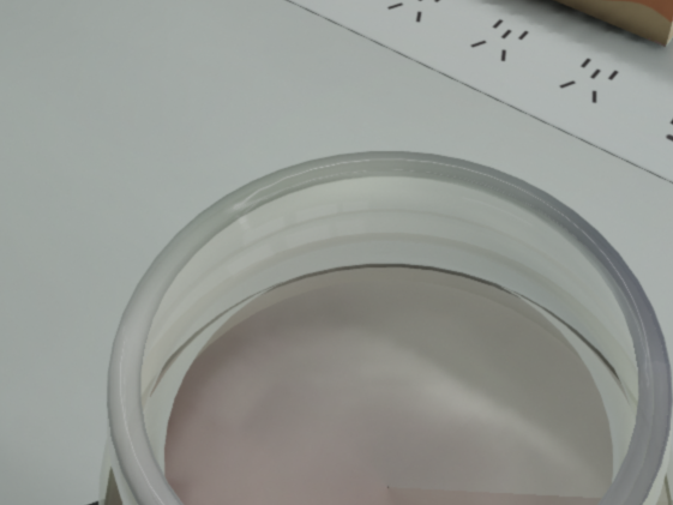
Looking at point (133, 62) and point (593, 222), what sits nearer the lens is point (593, 222).
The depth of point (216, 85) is 42.7cm.
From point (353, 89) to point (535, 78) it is 7.3cm.
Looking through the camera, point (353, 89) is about 42.4cm away.
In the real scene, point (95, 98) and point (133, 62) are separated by 2.4cm, point to point.
